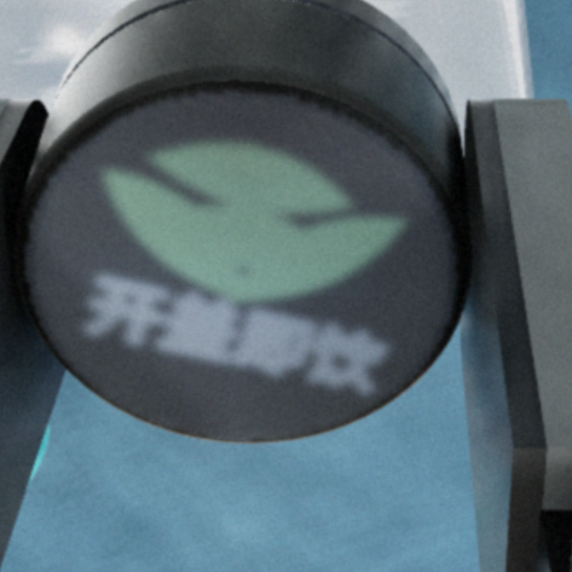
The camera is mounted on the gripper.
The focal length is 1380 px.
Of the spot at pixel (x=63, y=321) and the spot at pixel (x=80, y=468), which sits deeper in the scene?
spot at pixel (x=80, y=468)
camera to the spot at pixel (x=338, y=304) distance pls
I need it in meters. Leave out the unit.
0.090
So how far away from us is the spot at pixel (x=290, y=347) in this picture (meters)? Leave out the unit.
0.093
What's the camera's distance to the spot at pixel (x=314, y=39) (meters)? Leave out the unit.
0.086
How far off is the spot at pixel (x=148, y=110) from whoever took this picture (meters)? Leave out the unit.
0.082
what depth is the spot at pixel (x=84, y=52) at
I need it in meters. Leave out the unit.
0.094
